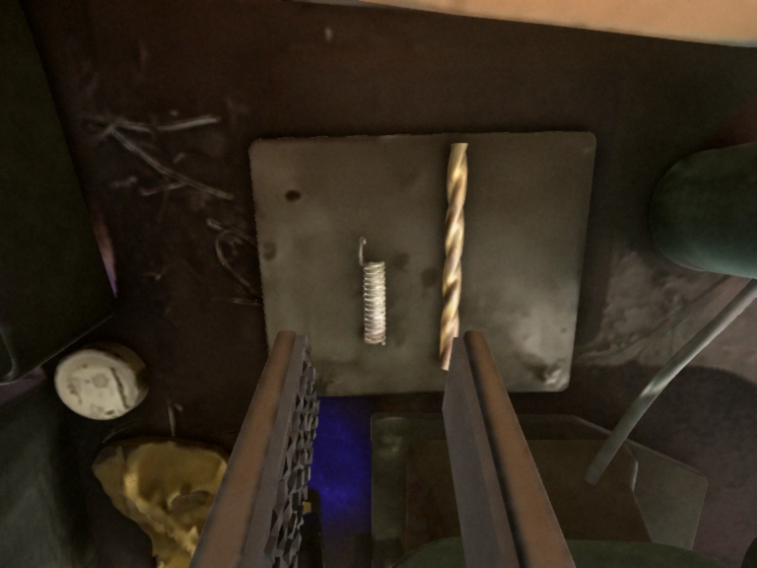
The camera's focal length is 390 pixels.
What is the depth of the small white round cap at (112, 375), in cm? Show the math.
Actual span ≈ 5.1 cm
Endpoints: (62, 400), (141, 361)
Span in the image = √((141 − 62)² + (400 − 361)²) = 88 px
Depth = focal length × actual span / span in the image = 390 × 5.1 / 88 = 22.6 cm
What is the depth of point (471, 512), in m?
0.065
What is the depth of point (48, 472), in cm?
24.0
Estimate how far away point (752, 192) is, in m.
0.164
